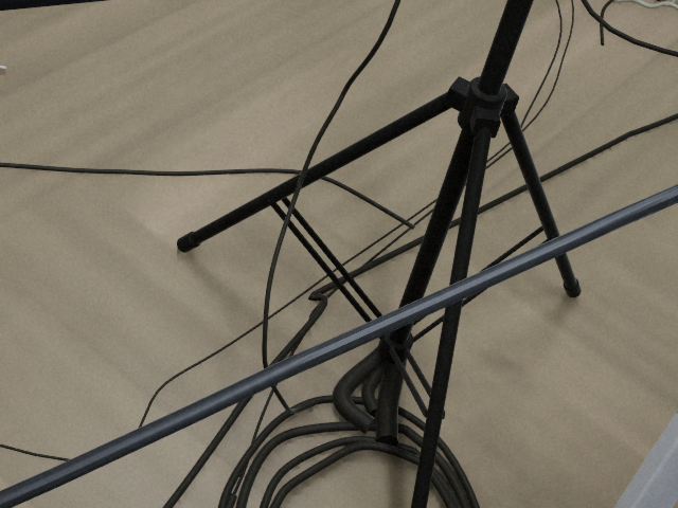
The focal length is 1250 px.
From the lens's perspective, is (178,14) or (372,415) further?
(178,14)

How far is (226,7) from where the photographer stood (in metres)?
1.92

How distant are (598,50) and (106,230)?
915 millimetres

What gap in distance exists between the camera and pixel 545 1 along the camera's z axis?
211.0 cm

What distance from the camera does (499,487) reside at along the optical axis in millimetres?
1406

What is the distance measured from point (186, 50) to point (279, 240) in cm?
66.4

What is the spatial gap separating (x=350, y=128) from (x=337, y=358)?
1.387 ft

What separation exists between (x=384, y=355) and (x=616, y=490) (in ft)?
1.01

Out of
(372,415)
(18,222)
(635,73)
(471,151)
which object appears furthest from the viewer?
(635,73)

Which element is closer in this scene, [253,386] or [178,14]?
[253,386]

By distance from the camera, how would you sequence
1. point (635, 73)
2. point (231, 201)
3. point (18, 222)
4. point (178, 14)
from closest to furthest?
1. point (18, 222)
2. point (231, 201)
3. point (178, 14)
4. point (635, 73)

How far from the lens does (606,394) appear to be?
1.53 m

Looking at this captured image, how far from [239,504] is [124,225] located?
424 millimetres

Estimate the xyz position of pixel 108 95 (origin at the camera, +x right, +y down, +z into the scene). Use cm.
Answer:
(-31.8, -21.9, 172.6)

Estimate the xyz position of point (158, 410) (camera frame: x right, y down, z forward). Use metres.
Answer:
(-0.200, 0.173, 1.385)

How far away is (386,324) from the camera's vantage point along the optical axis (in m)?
0.32

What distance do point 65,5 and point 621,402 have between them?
3.216 feet

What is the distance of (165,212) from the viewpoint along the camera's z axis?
1.60 metres

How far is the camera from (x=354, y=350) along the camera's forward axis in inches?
59.07

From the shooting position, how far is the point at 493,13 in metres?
2.06

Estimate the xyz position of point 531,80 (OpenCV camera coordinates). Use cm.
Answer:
(30.0, -27.0, 194.7)

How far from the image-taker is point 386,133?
127.7 centimetres

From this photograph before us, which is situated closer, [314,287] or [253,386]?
[253,386]
